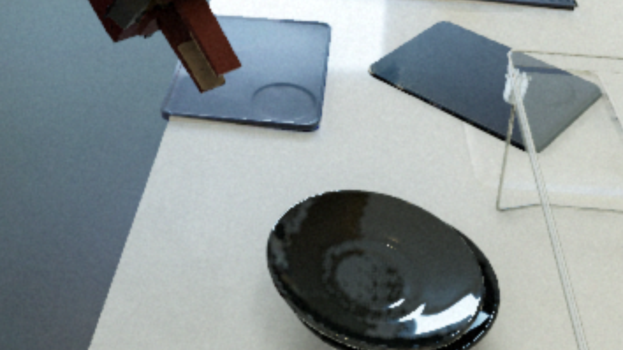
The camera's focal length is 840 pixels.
How far does the camera sit from the black saucer seen at [389, 275]?
a: 0.60 m
b: 0.32 m
c: 1.16 m
d: 2.21 m
=> a
What's the z-distance of pixel [263, 113] from the camera?
a: 0.78 m
b: 0.26 m
c: 0.15 m
d: 0.45 m
=> a
i need the depth for pixel [231, 116]
a: 0.77 m
b: 3.38 m
c: 0.37 m
d: 1.62 m
=> a
Estimate how far from the lens pixel [491, 271] is.
a: 0.61 m
b: 0.24 m
c: 0.38 m
=> a
Camera distance of pixel [396, 243]?
a: 1.30 m
b: 0.63 m
=> b
